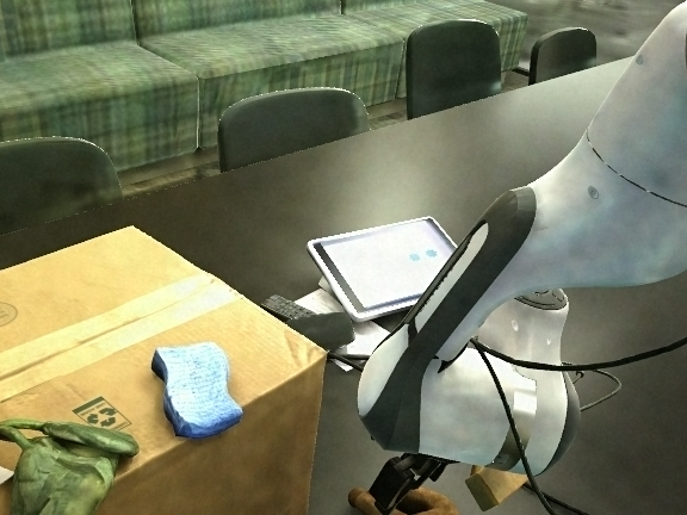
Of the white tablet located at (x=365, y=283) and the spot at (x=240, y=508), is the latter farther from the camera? No.
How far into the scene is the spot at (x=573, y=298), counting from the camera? 1485 millimetres.
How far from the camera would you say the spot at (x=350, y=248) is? 1406 millimetres.
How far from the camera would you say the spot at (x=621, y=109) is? 486 millimetres.
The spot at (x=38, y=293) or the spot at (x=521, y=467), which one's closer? The spot at (x=521, y=467).
